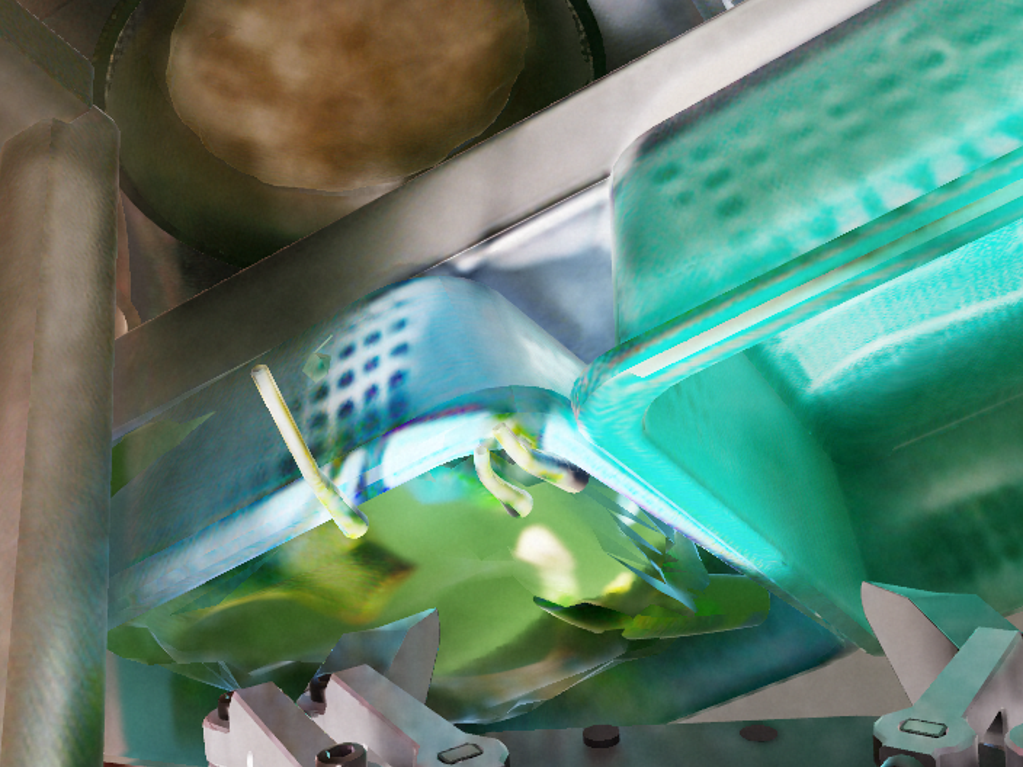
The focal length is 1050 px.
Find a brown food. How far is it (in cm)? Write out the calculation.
Position in the image: (289, 98)
Endpoints: (167, 65), (527, 34)
Span in pixels = √((527 − 167)² + (65 − 34)²) = 361 px
Actual span ≈ 20.6 cm
Distance from the camera = focal length × actual span / span in pixels = 1050 × 20.6 / 361 = 59.9 cm
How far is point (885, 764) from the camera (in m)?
0.11
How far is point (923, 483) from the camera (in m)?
0.55
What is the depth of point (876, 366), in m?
0.49
